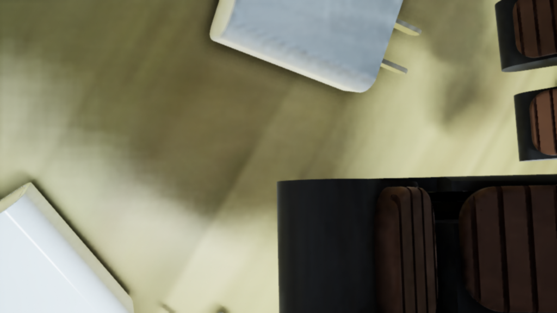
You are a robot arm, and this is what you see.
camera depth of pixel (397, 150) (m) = 0.171
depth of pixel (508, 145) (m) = 0.188
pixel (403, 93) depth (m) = 0.167
